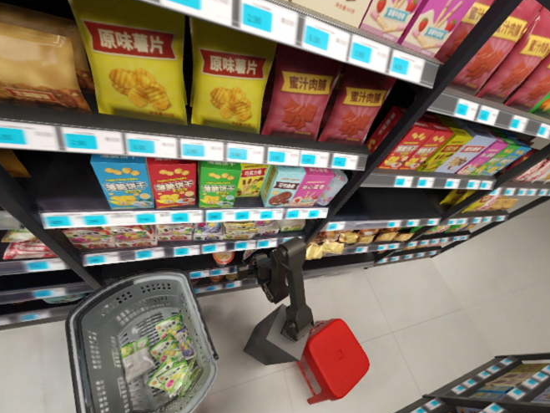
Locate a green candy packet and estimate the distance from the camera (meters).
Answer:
[169,343], 0.989 meters

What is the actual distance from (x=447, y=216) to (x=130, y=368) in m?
1.659

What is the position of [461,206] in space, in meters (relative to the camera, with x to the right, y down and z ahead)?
(0.932, -0.004, 1.047)

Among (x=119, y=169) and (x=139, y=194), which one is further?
(x=139, y=194)

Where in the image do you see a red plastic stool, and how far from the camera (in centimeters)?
(321,350), 96.3 centimeters

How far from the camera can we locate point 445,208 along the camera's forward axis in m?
1.249

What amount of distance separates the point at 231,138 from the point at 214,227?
0.410 metres

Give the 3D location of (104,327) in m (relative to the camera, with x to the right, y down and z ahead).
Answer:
(-0.672, 0.477, 0.858)

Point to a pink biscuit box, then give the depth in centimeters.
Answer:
(308, 185), 63.5 centimeters

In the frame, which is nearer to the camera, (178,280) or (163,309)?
(178,280)

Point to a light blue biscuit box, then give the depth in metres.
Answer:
[273, 195], 0.638 metres

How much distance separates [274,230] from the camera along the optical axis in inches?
33.66

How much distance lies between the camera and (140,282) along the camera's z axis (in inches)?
33.13

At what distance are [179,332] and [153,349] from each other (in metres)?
0.115

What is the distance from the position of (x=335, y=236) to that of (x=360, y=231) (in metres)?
0.195

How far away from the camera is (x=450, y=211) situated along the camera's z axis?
3.595 feet

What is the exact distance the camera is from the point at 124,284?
0.805 m

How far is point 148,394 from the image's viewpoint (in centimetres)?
88.7

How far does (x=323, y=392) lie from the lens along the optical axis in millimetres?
916

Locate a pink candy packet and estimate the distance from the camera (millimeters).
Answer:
(177, 229), 684 millimeters

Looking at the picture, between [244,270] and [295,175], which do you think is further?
[244,270]

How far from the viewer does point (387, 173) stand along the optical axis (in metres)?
0.685
